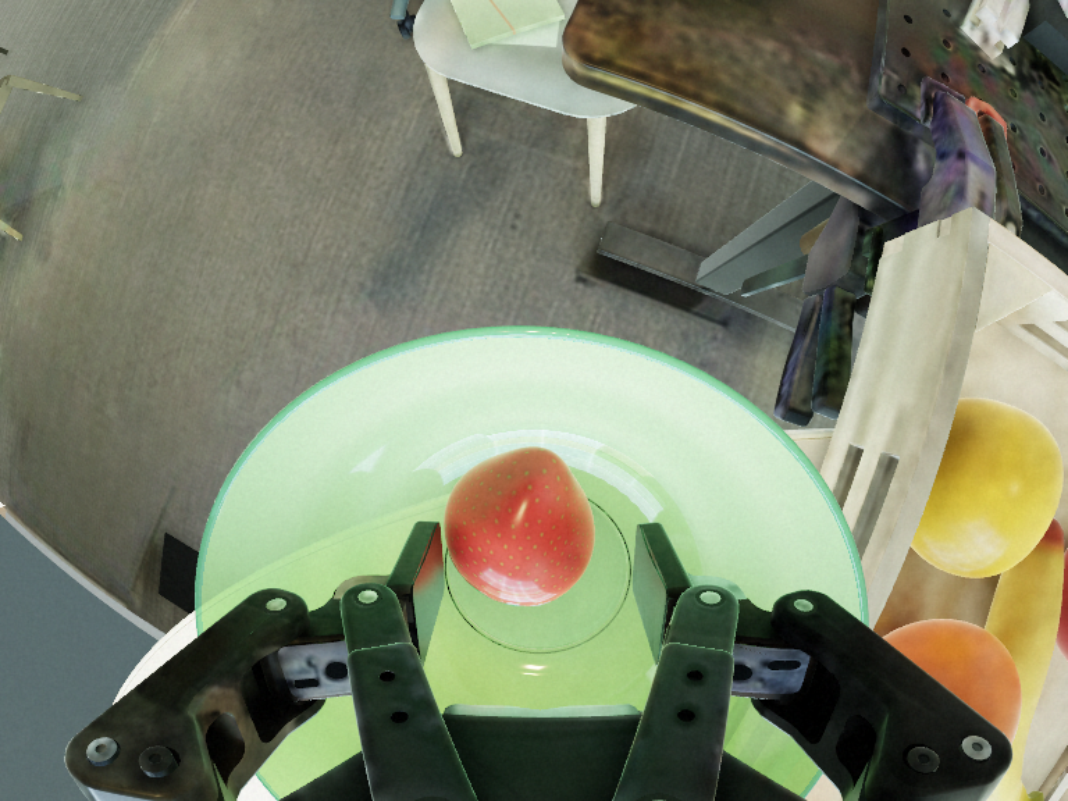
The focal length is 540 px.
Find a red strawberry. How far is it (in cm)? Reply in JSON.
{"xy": [518, 531], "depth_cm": 13.4}
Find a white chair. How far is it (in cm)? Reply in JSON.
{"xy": [529, 73], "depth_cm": 78.3}
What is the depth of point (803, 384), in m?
0.282
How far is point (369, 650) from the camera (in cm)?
7.7
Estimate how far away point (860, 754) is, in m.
0.072
